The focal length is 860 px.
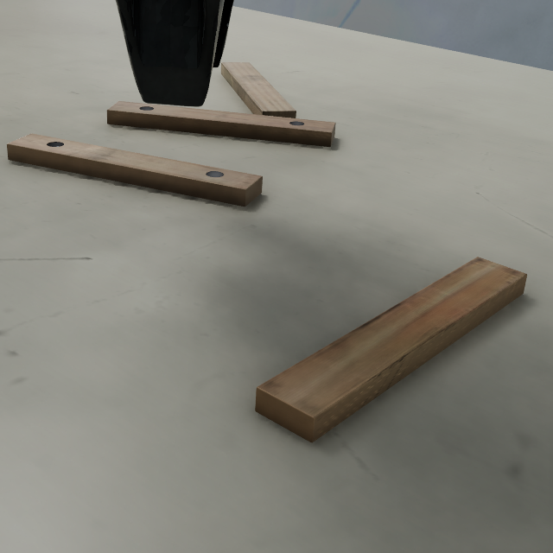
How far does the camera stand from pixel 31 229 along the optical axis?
29.9cm

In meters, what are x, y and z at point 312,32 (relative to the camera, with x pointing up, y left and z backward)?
(0.189, -0.028, -0.664)

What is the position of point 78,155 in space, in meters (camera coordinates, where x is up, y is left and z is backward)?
(0.050, 0.081, -0.351)

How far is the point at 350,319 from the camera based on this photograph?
25.3 cm

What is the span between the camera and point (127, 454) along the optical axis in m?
0.19

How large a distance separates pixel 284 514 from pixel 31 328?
9.9cm

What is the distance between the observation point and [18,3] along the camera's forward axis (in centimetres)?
71.2

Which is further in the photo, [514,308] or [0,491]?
[514,308]

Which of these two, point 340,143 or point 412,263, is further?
point 340,143

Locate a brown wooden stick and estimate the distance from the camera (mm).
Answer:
(341, 372), 213 mm

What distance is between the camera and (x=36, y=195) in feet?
1.08

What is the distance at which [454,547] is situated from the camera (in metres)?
0.17

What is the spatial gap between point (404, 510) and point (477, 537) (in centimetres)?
1.6

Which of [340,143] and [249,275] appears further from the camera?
[340,143]

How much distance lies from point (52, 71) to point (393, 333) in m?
0.35

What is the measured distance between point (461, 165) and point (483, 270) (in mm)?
128

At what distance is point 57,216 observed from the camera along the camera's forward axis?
31.1cm

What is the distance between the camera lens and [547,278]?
0.29 metres
